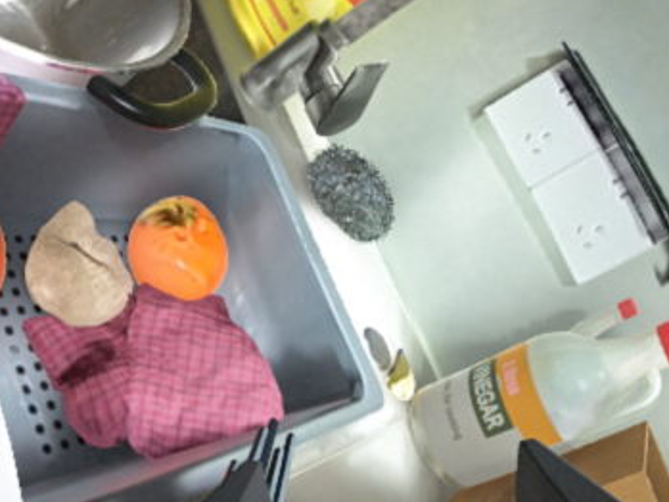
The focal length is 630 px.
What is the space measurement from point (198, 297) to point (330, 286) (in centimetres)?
10.1

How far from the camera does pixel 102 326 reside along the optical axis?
388 millimetres

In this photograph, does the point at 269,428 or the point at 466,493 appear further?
the point at 466,493

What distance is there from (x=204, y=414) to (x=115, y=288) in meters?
0.101

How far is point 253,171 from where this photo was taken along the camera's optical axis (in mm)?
484

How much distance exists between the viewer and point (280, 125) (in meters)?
0.543

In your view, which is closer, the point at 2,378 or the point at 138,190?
the point at 2,378

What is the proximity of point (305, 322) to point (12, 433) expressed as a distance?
224mm

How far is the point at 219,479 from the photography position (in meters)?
0.293

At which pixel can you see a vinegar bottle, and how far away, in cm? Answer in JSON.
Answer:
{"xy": [510, 403], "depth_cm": 41.9}

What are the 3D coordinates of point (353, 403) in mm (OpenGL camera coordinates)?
(13, -104, -418)

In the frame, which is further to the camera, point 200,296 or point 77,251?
point 200,296

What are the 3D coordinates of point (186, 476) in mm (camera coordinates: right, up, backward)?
(-71, -106, -279)

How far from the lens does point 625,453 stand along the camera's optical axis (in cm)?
36.0

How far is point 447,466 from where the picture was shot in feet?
1.478

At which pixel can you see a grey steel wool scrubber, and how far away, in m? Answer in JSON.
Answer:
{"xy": [359, 219], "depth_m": 0.502}

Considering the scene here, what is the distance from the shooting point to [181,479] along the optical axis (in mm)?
275

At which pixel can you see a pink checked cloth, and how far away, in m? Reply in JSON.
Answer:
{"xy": [209, 393], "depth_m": 0.391}

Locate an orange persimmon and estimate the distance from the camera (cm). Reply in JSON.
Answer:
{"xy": [160, 251], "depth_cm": 41.2}

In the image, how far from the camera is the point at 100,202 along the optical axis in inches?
17.17

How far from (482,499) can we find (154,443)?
0.237 meters
